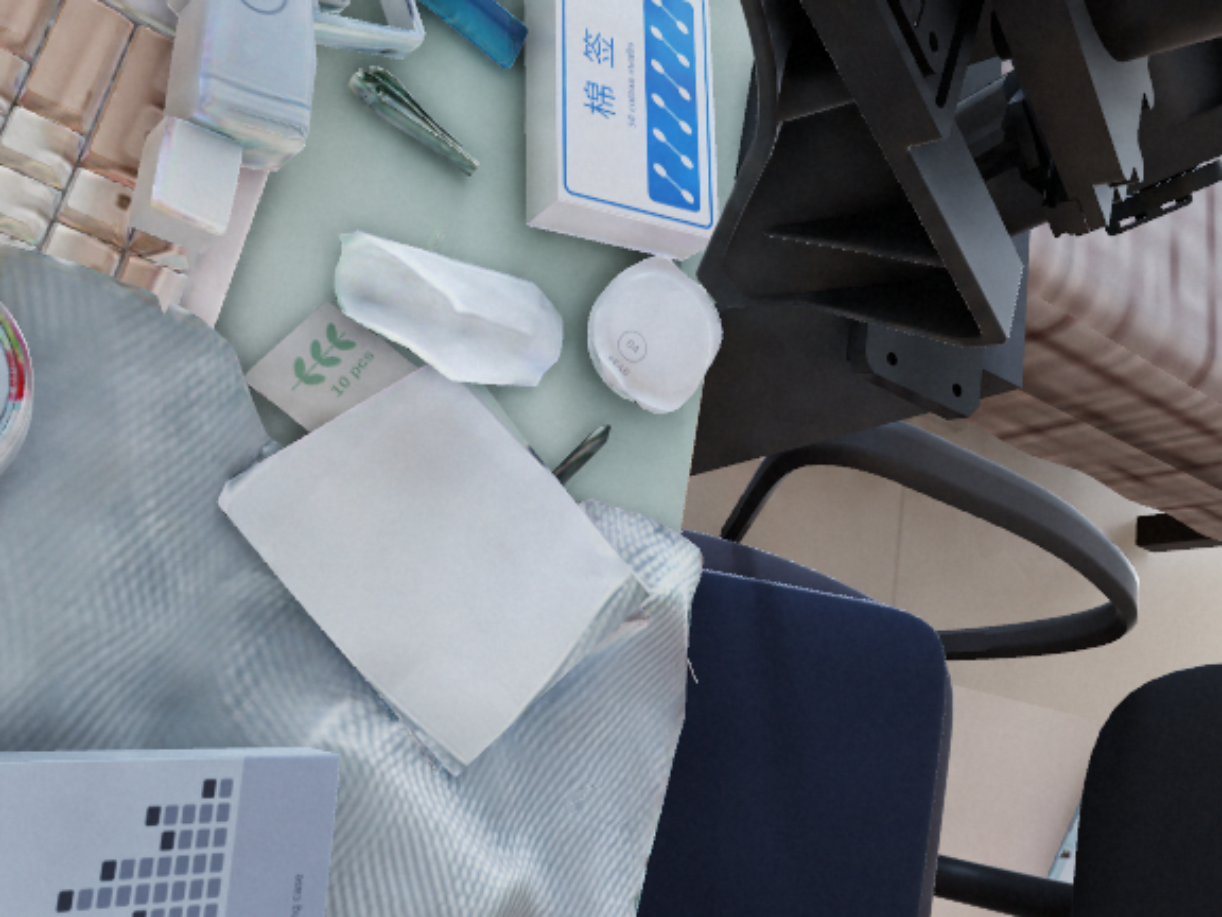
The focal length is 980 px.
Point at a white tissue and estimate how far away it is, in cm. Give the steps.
Position in the image: (518, 325)
Opposite edges: (333, 283), (559, 350)
Apparent size = sqrt((559 - 333)**2 + (350 - 283)**2) = 236 px
True size ~ 9.0 cm
Distance from the camera = focal length * true size / apparent size = 980 * 9.0 / 236 = 37.4 cm
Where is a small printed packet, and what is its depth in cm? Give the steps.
Position in the image: (340, 355)
Opposite edges: (290, 333), (360, 403)
Apparent size = sqrt((360 - 290)**2 + (403 - 333)**2) = 99 px
True size ~ 3.2 cm
Distance from the camera = focal length * true size / apparent size = 980 * 3.2 / 99 = 31.7 cm
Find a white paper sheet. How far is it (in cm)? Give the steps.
Position in the image: (465, 552)
Opposite edges: (331, 421), (551, 686)
Apparent size = sqrt((551 - 331)**2 + (686 - 421)**2) = 344 px
True size ~ 11.9 cm
Distance from the camera = focal length * true size / apparent size = 980 * 11.9 / 344 = 33.9 cm
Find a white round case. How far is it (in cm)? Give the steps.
Position in the image: (631, 332)
Opposite edges: (602, 291), (701, 377)
Apparent size = sqrt((701 - 602)**2 + (377 - 291)**2) = 131 px
True size ~ 5.3 cm
Distance from the camera = focal length * true size / apparent size = 980 * 5.3 / 131 = 39.6 cm
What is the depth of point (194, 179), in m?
0.270
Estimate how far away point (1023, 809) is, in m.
1.580
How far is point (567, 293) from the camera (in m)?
0.395
